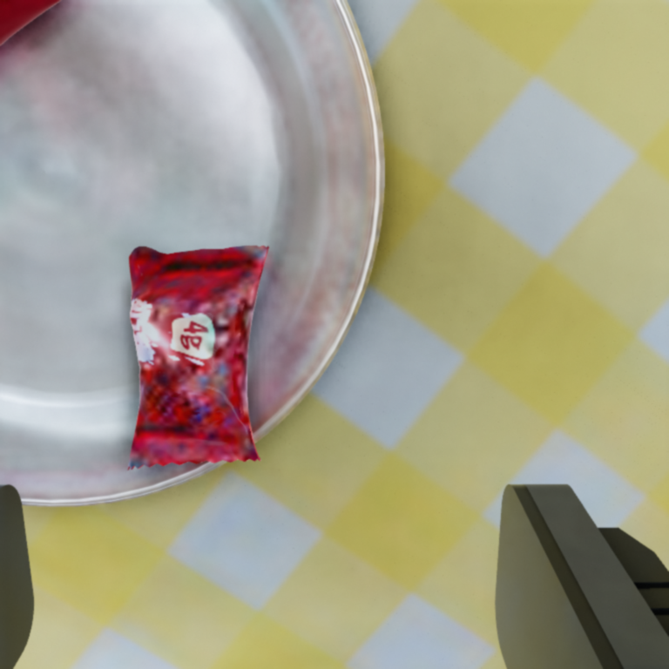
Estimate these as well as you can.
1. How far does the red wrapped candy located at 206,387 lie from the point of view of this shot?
152 mm, roughly.
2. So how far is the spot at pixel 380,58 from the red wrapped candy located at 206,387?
Roughly 74 mm in a straight line.
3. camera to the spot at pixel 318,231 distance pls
It's 154 mm away.
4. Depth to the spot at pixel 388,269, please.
Depth: 163 mm.
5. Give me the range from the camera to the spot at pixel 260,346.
Somewhere near 162 mm.
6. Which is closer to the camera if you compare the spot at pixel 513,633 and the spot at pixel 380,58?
The closer one is the spot at pixel 513,633.
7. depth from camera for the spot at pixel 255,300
Roughly 157 mm.
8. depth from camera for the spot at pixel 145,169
About 156 mm from the camera.
